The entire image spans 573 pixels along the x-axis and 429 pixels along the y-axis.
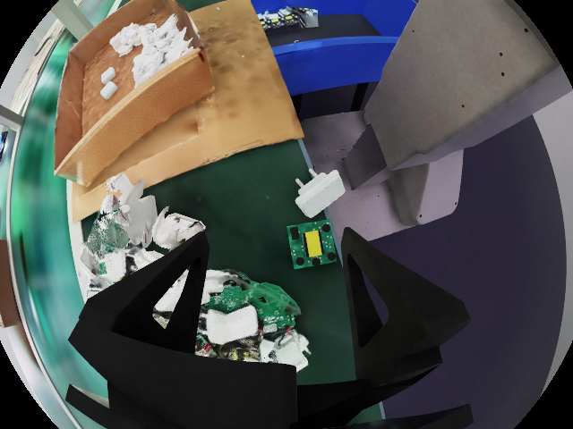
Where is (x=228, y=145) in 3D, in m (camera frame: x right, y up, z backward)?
(-0.067, 0.080, -0.234)

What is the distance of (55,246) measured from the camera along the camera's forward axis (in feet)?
0.736

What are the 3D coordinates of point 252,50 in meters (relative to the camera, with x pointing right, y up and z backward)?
(-0.049, 0.242, -0.251)

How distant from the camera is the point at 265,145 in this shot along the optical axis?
0.768 ft

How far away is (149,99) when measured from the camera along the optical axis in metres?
0.190

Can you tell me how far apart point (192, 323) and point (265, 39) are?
14.28 inches

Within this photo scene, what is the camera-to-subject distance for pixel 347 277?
0.345 feet

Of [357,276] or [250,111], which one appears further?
[250,111]

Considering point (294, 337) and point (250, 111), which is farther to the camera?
point (250, 111)

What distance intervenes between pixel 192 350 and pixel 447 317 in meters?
0.111

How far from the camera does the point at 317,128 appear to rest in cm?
75.7

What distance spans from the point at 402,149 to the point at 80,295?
0.617 metres

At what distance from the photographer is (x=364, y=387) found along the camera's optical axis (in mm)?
64

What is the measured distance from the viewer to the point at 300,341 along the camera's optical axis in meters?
0.199

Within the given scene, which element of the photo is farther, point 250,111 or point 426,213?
point 426,213

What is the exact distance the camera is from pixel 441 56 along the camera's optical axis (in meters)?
0.171

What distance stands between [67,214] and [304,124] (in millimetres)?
767
